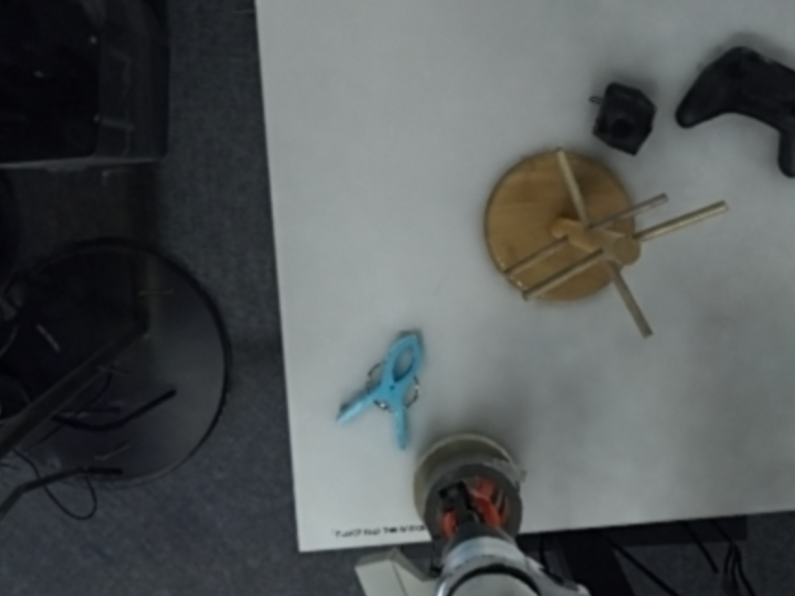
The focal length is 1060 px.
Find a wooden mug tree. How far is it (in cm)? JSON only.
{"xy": [558, 210], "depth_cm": 114.9}
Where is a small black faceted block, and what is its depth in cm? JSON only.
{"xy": [621, 130], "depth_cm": 111.4}
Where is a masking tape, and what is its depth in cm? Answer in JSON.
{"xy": [424, 465], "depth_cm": 114.0}
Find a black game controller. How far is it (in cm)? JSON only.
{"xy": [743, 69], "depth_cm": 111.6}
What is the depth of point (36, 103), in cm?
144.5
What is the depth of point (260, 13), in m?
1.151
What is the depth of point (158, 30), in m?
1.845
